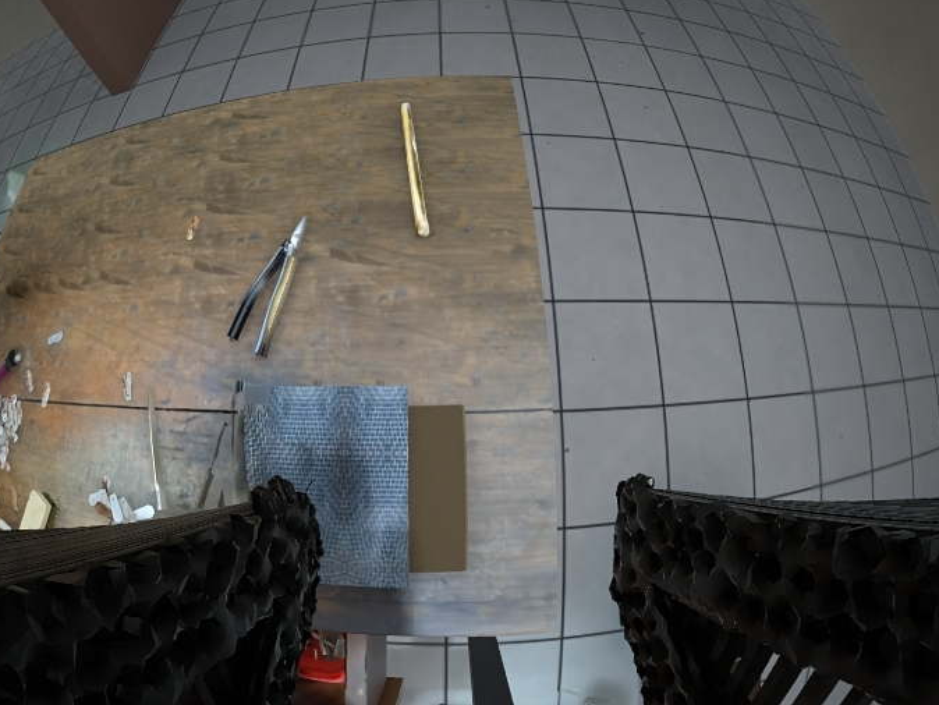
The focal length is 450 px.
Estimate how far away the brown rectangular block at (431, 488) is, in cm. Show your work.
Real size ~ 4.1 cm
Endpoints: (408, 488), (467, 488)
Apparent size = 467 - 408 = 59 px
Distance = focal length * real size / apparent size = 450 * 4.1 / 59 = 31.3 cm
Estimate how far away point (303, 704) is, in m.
0.359
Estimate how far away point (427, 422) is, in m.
0.318
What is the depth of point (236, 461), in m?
0.315
